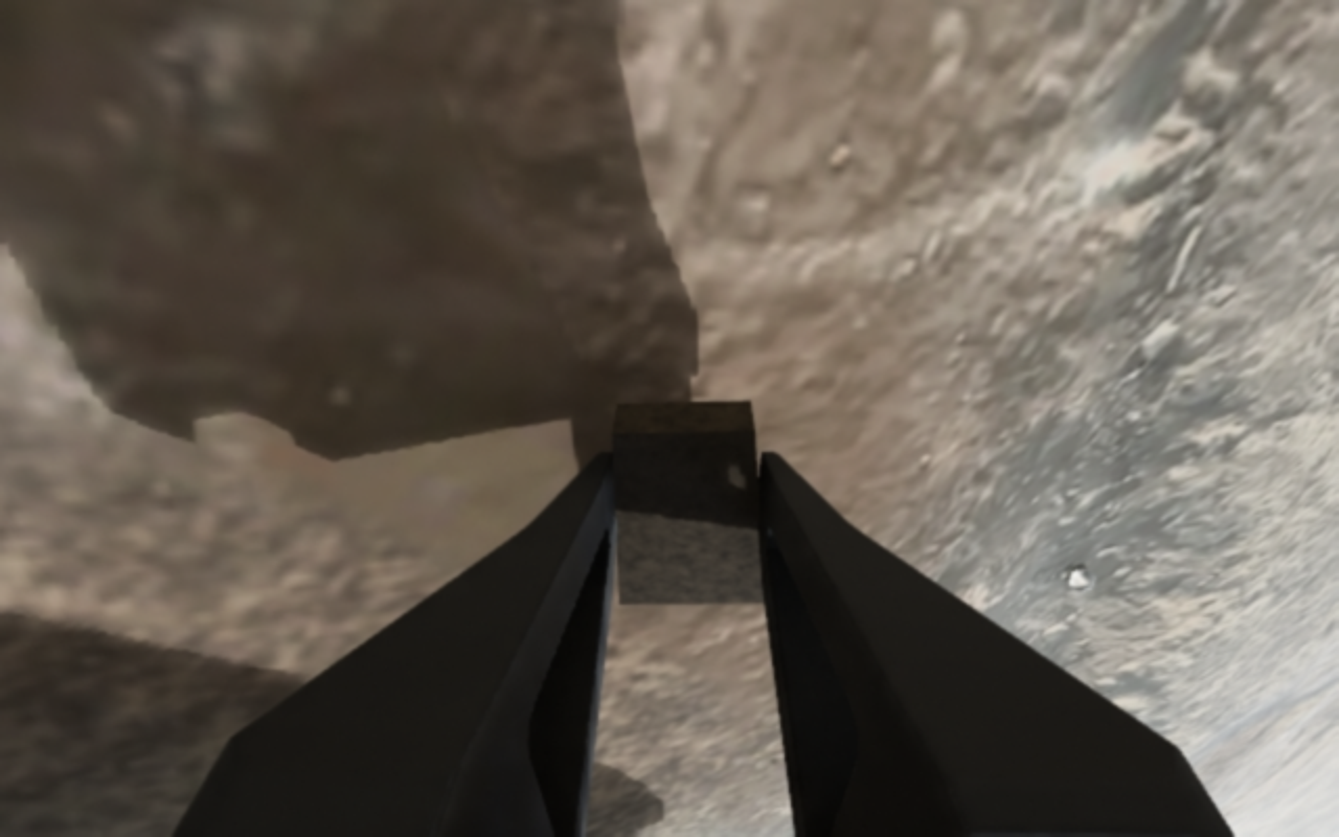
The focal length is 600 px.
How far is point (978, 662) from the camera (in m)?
0.053
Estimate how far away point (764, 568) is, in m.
0.109
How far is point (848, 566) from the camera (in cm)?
7.0
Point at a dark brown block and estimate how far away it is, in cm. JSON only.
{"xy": [685, 503], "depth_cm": 11.3}
